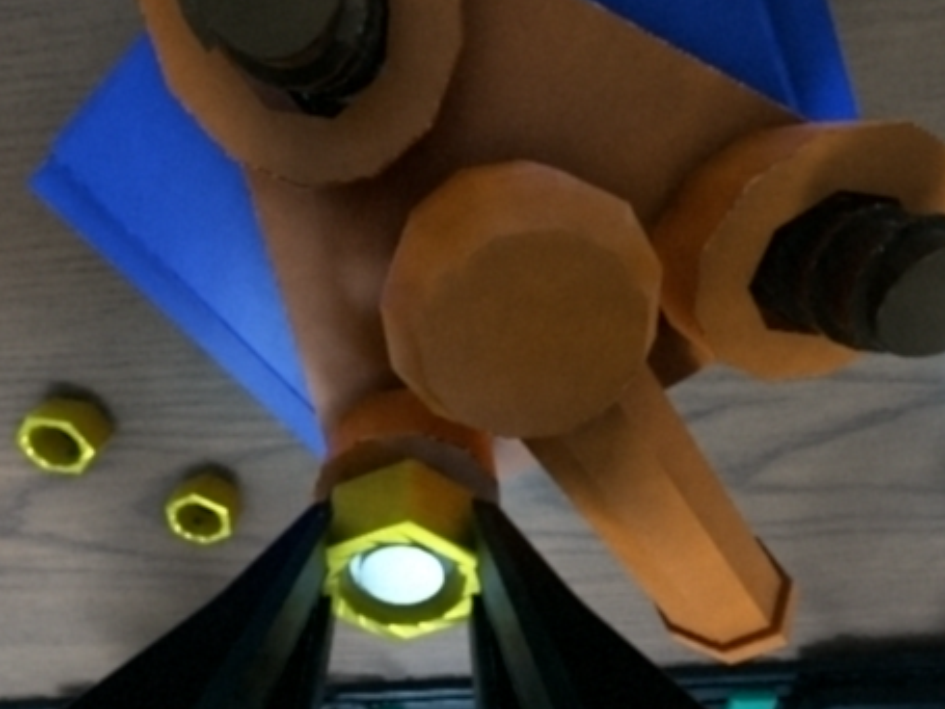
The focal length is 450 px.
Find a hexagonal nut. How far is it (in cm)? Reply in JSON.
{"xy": [403, 489], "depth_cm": 8.0}
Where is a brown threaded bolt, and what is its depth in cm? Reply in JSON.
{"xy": [894, 281], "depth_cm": 5.7}
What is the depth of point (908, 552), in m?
0.248
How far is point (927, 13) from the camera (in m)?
0.139
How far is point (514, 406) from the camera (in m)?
0.068
